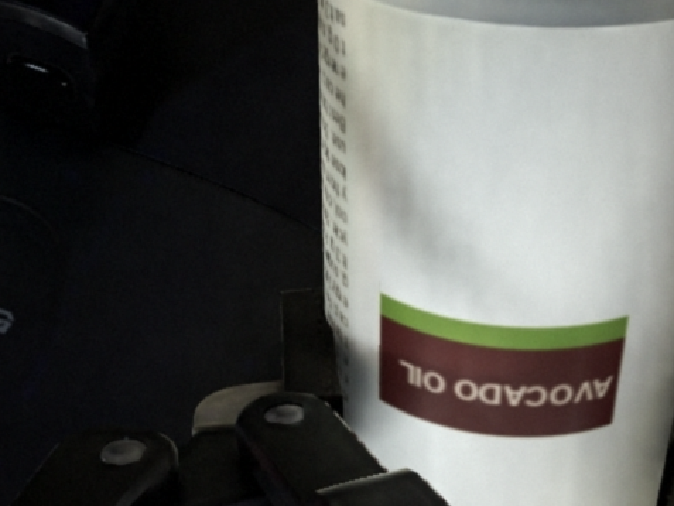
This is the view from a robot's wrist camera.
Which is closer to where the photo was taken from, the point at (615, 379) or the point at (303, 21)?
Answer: Looking at the point at (615, 379) and the point at (303, 21), the camera sits closer to the point at (615, 379).
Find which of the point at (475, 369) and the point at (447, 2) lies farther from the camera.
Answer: Of the point at (475, 369) and the point at (447, 2), the one farther from the camera is the point at (475, 369).
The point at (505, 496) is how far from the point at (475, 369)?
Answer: Taking depth into account, the point at (475, 369) and the point at (505, 496) are 2.1 cm apart.
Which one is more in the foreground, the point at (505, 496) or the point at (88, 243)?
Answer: The point at (505, 496) and the point at (88, 243) differ in depth, and the closer of them is the point at (505, 496).
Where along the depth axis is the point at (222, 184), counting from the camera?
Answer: From the viewpoint of this photo, the point at (222, 184) is 30.6 cm away.
